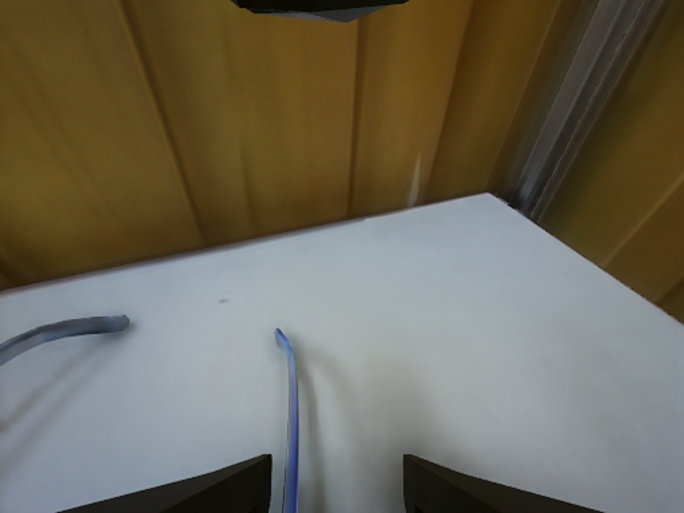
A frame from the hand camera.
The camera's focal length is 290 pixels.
Prompt: Of the spot at pixel (x=86, y=190) and the blue framed sunglasses located at (x=14, y=350), which lies nearer to the camera?
Response: blue framed sunglasses located at (x=14, y=350)

Prompt: If I'm looking through this camera, how far away is the spot at pixel (x=450, y=247) (m)?
Response: 0.215

Prompt: How far off is the blue framed sunglasses located at (x=14, y=350) from the spot at pixel (x=637, y=76) (m)?
Response: 0.413

